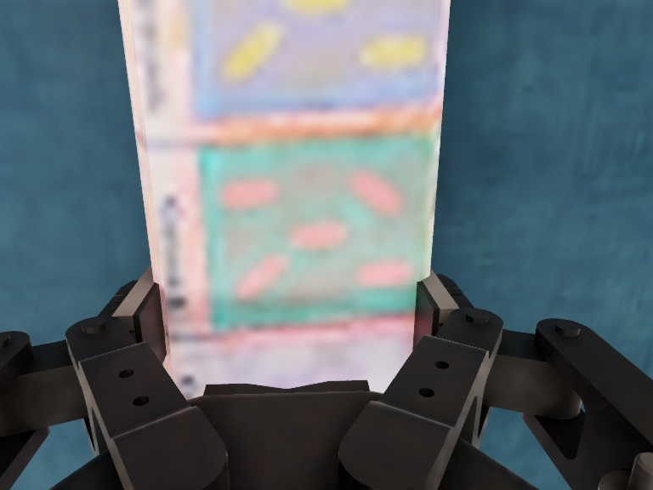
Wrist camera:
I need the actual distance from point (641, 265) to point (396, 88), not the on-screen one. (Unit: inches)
6.1in
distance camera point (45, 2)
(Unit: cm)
16.1cm
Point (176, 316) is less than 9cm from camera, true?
no
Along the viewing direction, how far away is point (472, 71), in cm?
17.8cm
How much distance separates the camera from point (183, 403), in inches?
2.9in
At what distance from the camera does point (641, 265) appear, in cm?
20.9cm
